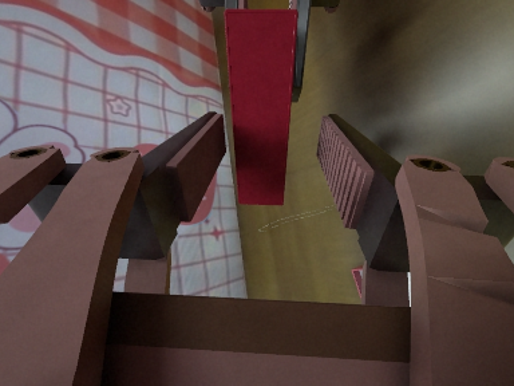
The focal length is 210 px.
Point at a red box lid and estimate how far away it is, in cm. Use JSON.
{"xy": [263, 130], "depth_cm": 9.3}
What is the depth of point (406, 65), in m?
0.20
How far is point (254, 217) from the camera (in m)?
0.35
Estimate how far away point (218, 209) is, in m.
0.37
